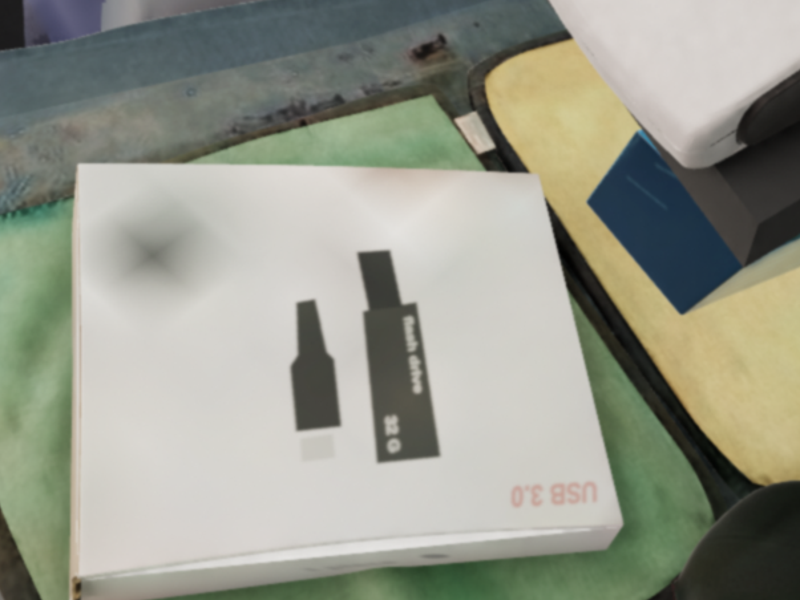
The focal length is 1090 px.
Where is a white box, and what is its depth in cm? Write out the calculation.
Pixel: (281, 448)
Edge pixels: (73, 386), (590, 386)
Size in the image = 590 − 73 = 517 px
Real size ≈ 20.1 cm
Depth = focal length × real size ÷ size in the image = 1090 × 20.1 ÷ 517 = 42.4 cm
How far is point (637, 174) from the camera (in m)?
0.336
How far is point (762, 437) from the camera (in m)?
0.520
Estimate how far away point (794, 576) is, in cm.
40.1
